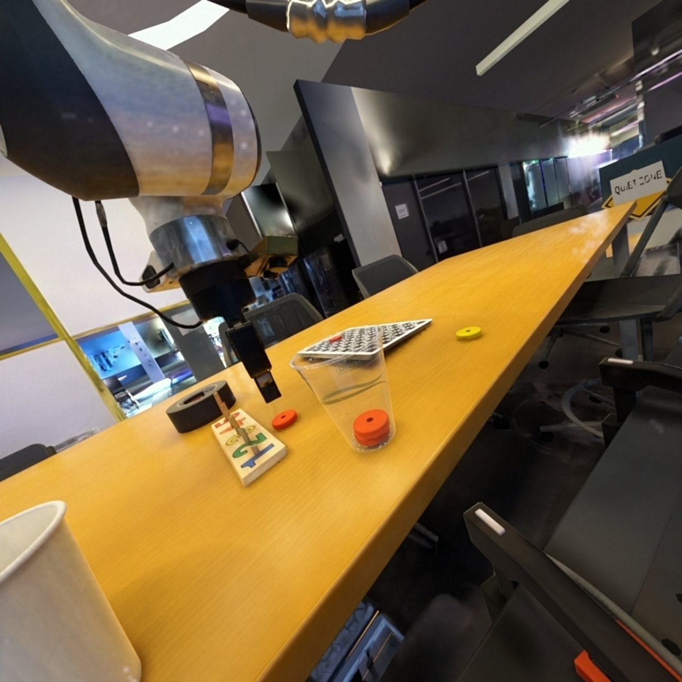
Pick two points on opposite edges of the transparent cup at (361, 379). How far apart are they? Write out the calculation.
True span: about 11.7 cm
Endpoints: (328, 336), (395, 424)
Apparent span = sqrt((395 - 328)^2 + (424 - 336)^2) = 111 px
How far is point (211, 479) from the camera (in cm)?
30.1
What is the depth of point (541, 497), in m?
1.069
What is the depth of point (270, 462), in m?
0.278
